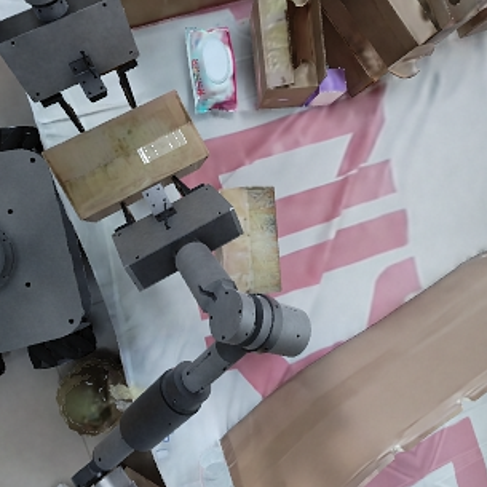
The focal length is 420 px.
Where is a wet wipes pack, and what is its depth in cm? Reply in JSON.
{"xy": [208, 72], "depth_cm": 86.8}
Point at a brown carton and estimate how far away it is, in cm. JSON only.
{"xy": [101, 179], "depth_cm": 59.5}
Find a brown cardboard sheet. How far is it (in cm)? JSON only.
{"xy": [337, 452], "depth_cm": 64.3}
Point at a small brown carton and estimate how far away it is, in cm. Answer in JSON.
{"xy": [288, 69], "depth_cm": 81.9}
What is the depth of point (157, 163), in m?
0.612
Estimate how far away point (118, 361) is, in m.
1.376
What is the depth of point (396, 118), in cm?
104.7
